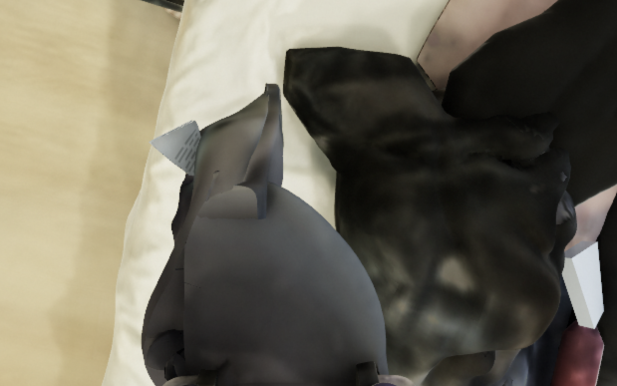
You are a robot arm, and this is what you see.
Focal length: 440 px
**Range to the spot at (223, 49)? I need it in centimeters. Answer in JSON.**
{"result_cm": 38.1}

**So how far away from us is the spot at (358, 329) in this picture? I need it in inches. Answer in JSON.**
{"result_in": 6.2}

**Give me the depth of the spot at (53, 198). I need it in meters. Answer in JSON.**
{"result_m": 1.116}

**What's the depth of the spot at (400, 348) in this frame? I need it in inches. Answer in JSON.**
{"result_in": 12.6}

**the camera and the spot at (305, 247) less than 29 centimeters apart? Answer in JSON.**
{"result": true}

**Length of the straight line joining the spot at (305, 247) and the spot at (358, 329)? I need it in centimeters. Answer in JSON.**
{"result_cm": 3.5}

